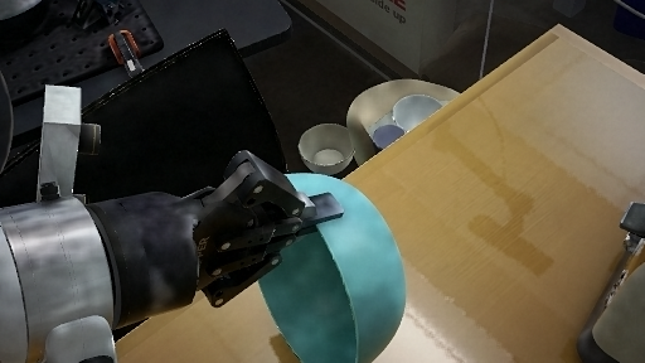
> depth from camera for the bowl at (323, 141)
approx. 189.4 cm
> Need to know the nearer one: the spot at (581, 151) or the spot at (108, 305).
the spot at (108, 305)
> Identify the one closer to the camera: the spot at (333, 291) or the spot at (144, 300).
the spot at (144, 300)
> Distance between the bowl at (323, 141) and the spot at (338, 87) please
approx. 20.4 cm
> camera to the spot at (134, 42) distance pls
approx. 87.4 cm
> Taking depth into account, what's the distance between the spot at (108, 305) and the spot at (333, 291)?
approx. 29.0 cm
